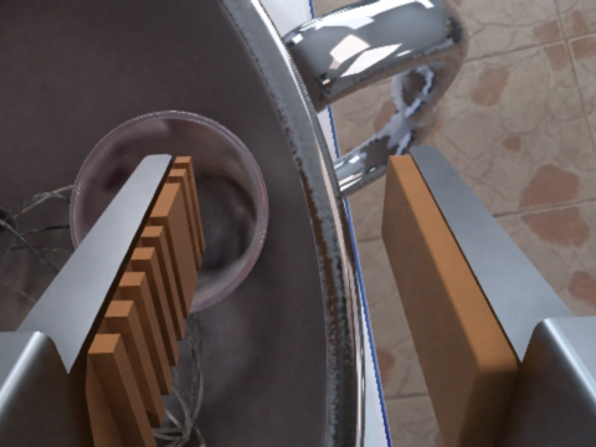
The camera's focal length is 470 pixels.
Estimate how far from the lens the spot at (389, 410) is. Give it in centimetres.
approx. 96.0 centimetres
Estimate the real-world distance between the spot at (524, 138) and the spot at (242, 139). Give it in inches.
approx. 35.8 inches
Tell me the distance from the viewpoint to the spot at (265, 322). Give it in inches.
approx. 9.0 inches
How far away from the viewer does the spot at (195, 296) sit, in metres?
approx. 0.171 metres
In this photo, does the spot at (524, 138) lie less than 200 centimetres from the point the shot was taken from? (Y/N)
Y
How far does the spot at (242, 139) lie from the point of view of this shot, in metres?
approx. 0.207 metres
